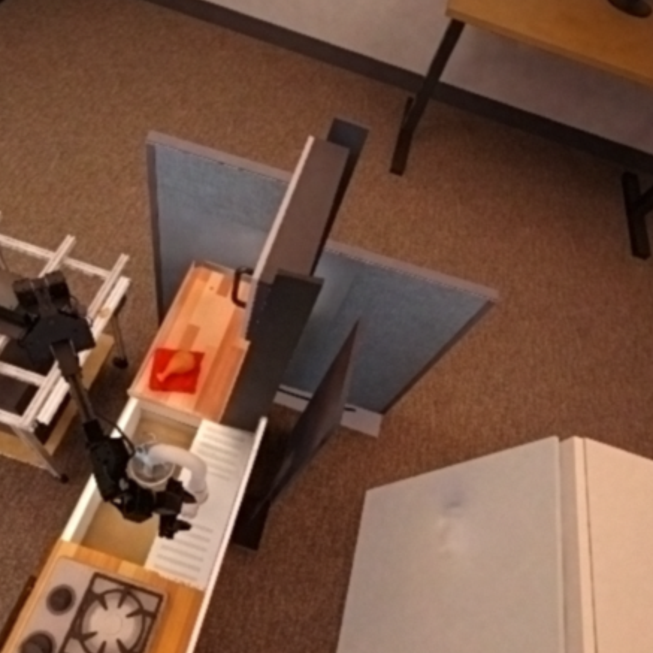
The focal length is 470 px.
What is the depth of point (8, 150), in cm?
200.9
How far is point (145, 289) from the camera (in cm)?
179.3
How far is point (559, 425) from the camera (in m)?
1.811
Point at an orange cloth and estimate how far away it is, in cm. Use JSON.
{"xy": [169, 381], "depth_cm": 104.1}
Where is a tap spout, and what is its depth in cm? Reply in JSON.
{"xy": [196, 478], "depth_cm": 79.8}
